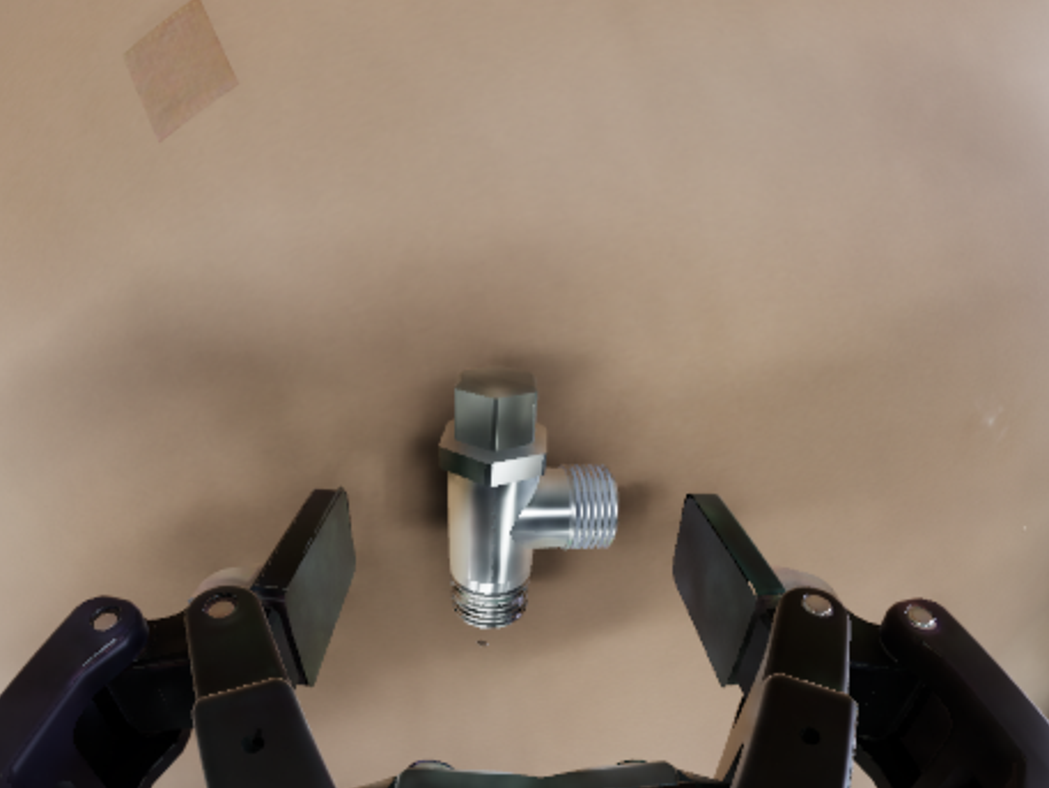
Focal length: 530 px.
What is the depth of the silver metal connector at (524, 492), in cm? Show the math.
Real size ~ 3.5 cm
Opposite edges: (447, 500), (614, 484)
Size in the image = sqrt((614 - 447)**2 + (500 - 484)**2) = 168 px
Depth = focal length * real size / size in the image = 530 * 3.5 / 168 = 11.0 cm
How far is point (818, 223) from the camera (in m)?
0.100
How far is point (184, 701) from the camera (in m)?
0.065
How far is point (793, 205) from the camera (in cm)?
9.8
